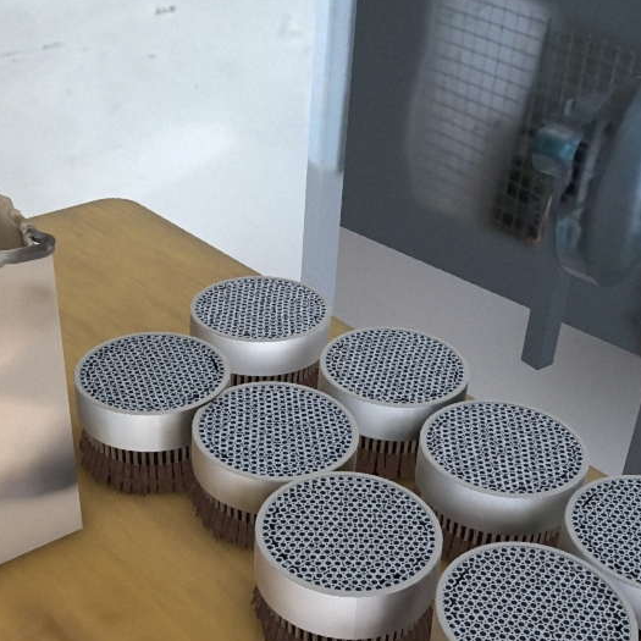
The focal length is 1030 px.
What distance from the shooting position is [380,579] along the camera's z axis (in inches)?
18.69

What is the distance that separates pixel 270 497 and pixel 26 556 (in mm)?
140

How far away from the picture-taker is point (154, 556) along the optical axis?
55.7cm

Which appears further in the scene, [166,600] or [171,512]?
[171,512]

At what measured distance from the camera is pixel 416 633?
503 millimetres

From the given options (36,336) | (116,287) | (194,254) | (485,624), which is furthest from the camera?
(194,254)

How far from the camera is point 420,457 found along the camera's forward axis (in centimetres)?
56.4

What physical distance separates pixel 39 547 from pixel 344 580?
18.4 centimetres

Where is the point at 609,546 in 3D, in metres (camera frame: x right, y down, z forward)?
(0.143, 0.111, 0.503)

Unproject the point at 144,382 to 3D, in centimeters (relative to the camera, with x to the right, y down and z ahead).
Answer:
(-10.2, 3.6, 60.0)

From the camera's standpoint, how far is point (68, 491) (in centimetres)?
55.3

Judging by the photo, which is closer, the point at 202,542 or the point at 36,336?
the point at 36,336

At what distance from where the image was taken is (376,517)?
0.51m

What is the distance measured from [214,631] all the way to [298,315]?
23.5cm

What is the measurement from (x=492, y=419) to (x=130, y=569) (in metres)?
0.22

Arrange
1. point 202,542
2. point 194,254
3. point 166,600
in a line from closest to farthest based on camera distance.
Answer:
point 166,600 → point 202,542 → point 194,254

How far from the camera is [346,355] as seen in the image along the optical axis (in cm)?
64.0

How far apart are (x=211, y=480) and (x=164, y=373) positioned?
89 mm

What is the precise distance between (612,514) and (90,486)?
0.29 metres

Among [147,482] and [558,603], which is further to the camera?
[147,482]

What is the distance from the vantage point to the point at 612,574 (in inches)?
19.08

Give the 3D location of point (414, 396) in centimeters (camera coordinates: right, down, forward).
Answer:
(5.6, 4.5, 60.9)

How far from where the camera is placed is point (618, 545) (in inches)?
19.87
